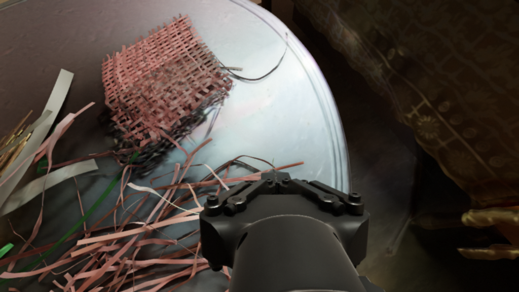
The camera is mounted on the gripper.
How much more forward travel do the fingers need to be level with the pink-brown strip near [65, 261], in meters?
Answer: 0.036 m
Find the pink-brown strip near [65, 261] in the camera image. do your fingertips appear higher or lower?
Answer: higher
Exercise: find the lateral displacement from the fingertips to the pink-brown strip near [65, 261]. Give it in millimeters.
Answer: left by 283 mm
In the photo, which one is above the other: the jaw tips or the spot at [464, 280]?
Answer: the jaw tips
